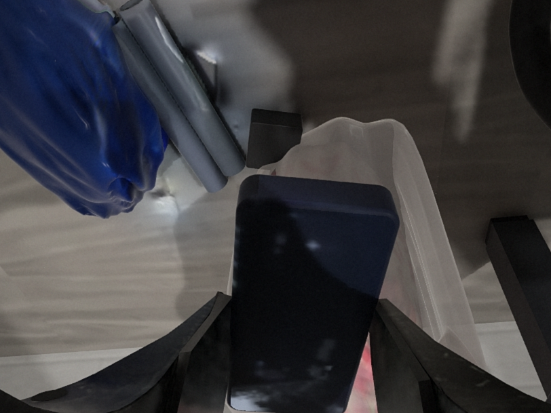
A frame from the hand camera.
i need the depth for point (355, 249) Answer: 4.8 inches
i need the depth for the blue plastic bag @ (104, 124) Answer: 12.4 inches
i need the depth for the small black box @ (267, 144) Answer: 16.7 inches
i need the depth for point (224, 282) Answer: 23.4 inches
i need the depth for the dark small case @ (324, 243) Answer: 4.8 inches
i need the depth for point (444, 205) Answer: 19.8 inches
